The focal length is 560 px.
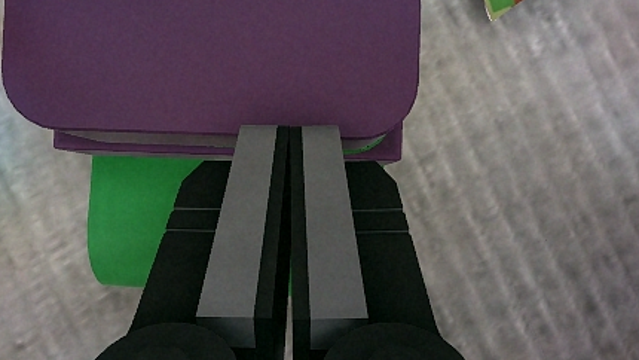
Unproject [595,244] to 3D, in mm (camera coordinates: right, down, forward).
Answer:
(78, 18, 159)

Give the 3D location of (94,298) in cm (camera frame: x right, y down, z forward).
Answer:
(-6.3, 3.3, 15.4)

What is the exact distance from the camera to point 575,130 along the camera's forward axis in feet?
0.523

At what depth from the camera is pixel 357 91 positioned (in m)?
0.079

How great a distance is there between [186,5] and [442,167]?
0.098 metres

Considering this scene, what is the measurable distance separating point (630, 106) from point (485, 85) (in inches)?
1.63

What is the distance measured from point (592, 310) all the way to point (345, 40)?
12.1 cm

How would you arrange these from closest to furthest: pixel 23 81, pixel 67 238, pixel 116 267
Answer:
pixel 23 81
pixel 116 267
pixel 67 238

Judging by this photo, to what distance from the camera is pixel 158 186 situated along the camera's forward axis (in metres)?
0.118

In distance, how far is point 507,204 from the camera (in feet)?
0.522

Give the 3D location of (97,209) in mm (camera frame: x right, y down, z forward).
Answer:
(-47, 6, 118)

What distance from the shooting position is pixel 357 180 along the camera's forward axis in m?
0.072

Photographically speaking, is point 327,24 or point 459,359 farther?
point 327,24

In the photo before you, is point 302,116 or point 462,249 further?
point 462,249

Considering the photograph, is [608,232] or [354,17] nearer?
[354,17]

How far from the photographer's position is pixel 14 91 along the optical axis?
7.8 cm

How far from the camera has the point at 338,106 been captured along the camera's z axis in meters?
0.079

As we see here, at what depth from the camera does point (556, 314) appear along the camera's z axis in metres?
0.159

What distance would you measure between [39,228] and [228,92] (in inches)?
4.05

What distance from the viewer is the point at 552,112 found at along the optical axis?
160mm

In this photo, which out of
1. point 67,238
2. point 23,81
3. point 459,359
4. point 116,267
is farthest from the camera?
point 67,238

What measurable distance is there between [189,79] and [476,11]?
109 millimetres
